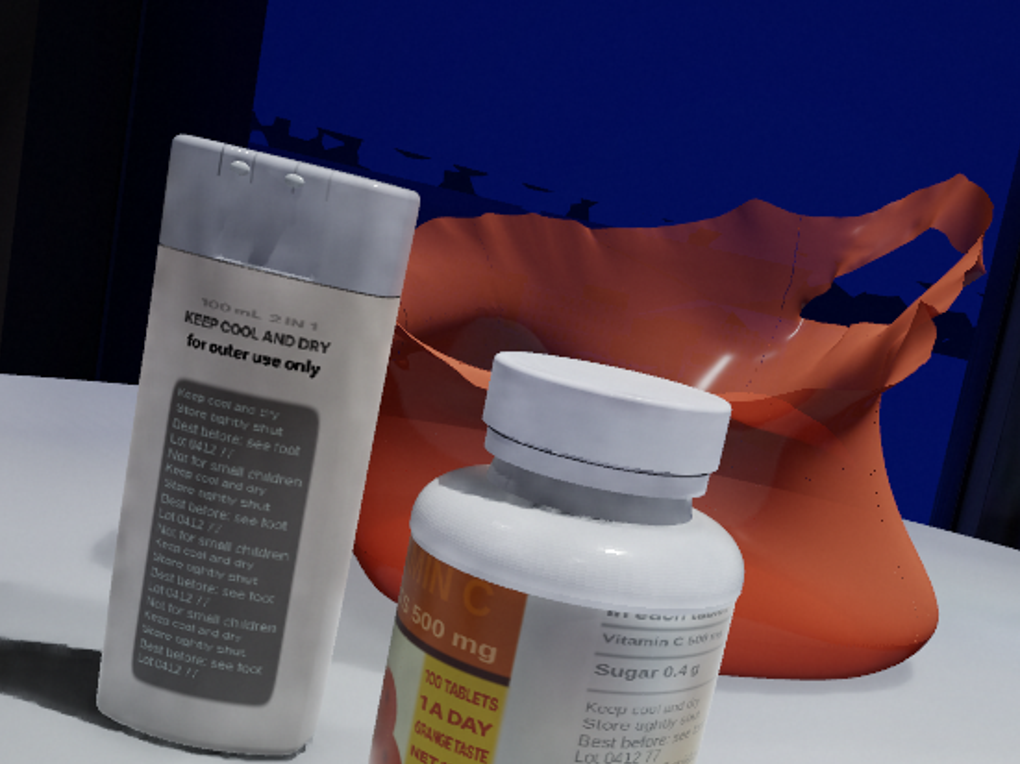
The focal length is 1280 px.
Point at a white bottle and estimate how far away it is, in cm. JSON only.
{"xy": [243, 585], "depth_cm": 25.0}
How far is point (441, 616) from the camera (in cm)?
19.4
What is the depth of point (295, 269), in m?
0.240
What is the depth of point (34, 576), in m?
0.335
